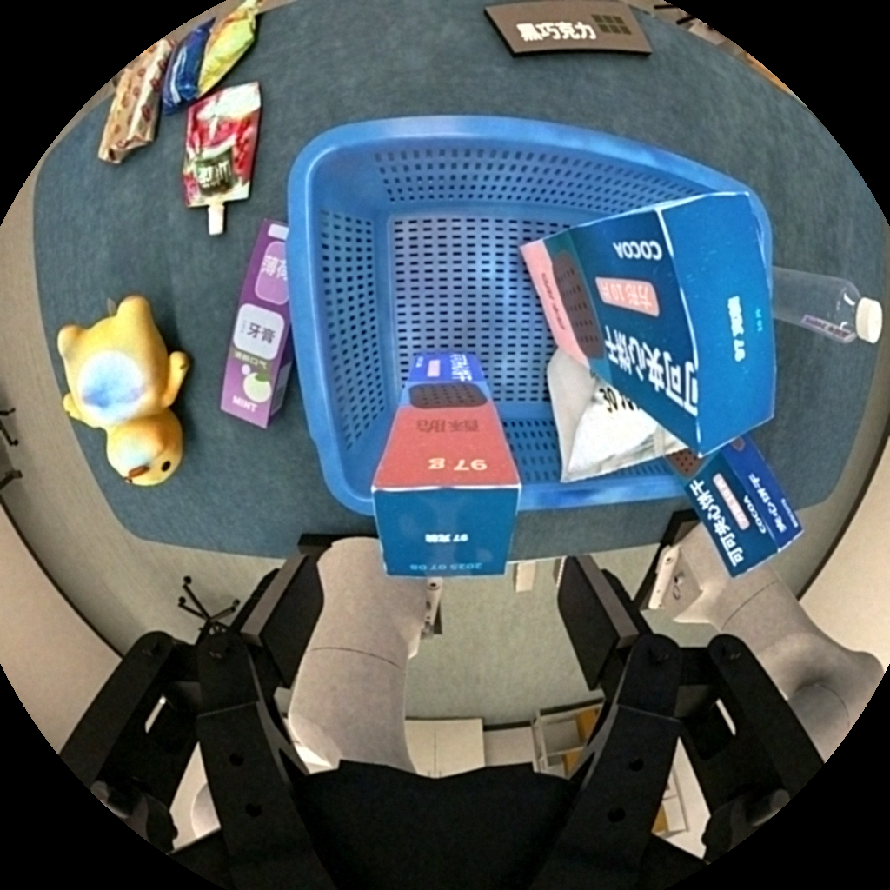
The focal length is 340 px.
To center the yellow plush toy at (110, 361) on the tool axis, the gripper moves 0.303 m left and 0.085 m up.
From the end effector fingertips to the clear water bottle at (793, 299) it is 0.382 m.
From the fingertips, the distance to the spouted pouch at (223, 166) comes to 0.360 m.
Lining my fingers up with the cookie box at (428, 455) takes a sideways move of 0.005 m left.
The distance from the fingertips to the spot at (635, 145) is 0.254 m.
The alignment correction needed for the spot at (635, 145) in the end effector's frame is 0.117 m right and 0.207 m up.
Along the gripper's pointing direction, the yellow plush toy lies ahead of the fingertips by 0.126 m.
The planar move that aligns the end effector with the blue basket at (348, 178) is 0.061 m left and 0.186 m up.
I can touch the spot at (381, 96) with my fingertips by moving 0.053 m left, 0.307 m up and 0.176 m forward.
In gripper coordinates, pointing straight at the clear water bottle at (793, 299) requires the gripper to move up.
